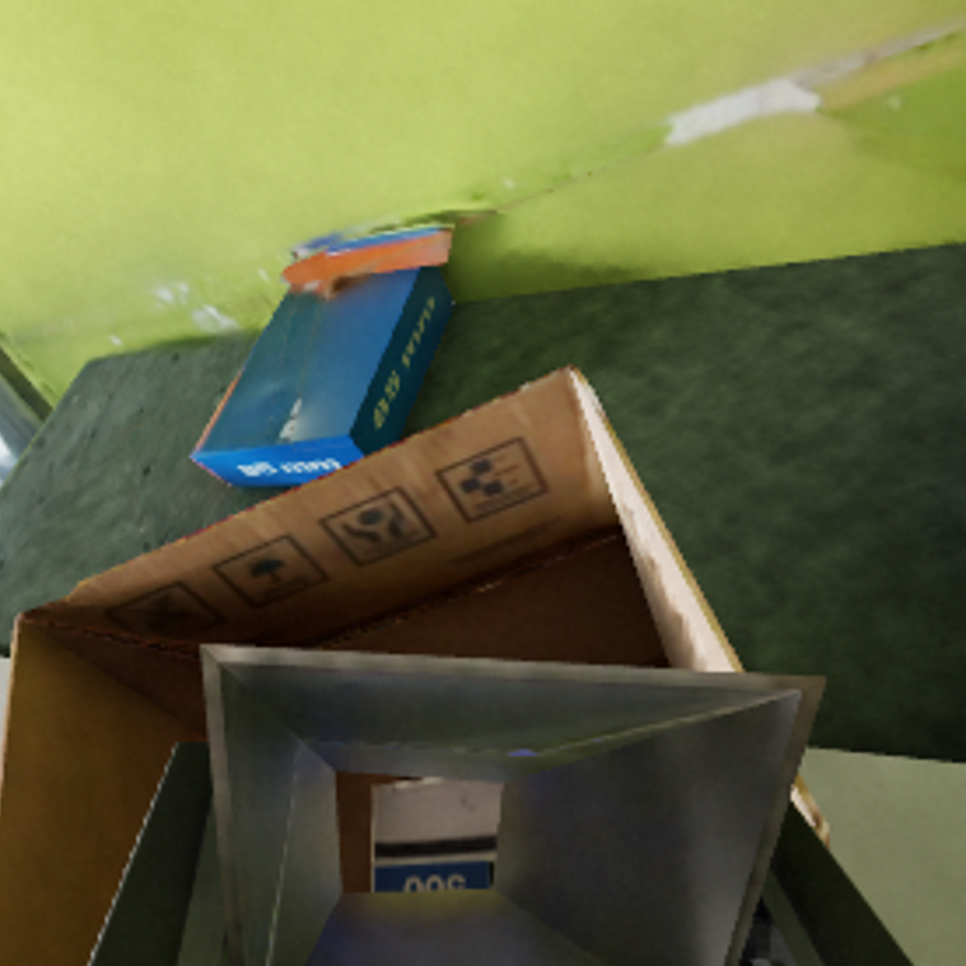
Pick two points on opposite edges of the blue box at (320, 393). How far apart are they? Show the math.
True size ≈ 24.8 cm
Endpoints: (274, 486), (404, 227)
Size in the image = sqrt((404 - 274)^2 + (486 - 227)^2) = 290 px
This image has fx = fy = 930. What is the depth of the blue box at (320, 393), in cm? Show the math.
Distance from the camera = focal length * true size / size in the image = 930 * 24.8 / 290 = 79.5 cm
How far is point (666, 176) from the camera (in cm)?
71.6
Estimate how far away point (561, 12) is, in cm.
64.5
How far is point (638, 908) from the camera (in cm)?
9.6
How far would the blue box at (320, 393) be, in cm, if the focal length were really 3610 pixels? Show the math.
Distance from the camera = focal length * true size / size in the image = 3610 * 24.8 / 290 = 308.7 cm
